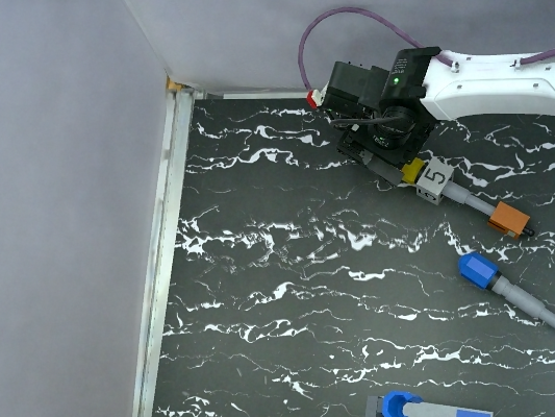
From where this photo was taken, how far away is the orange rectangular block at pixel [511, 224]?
106.1 cm.
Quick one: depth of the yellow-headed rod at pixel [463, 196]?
108.7 cm.
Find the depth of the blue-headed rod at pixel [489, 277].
103.8 cm.
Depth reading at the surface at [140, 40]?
116.5 cm.
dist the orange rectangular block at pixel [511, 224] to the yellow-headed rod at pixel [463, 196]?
7.7 cm.
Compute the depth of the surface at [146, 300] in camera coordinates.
118.9 cm.
